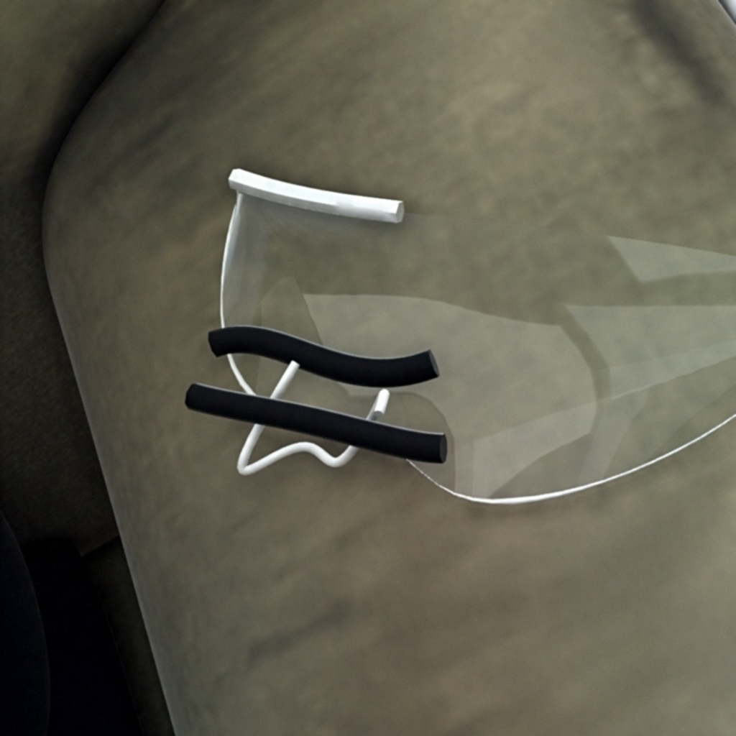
the safety glasses at (540, 324) vs pixel (19, 47) farther: pixel (19, 47)
pixel (76, 651) distance to camera: 18.2 inches
measured depth of pixel (103, 616): 19.1 inches
viewer distance to pixel (35, 504): 18.3 inches
closer: pixel (361, 377) or pixel (10, 108): pixel (361, 377)
pixel (23, 545) camera depth: 19.1 inches
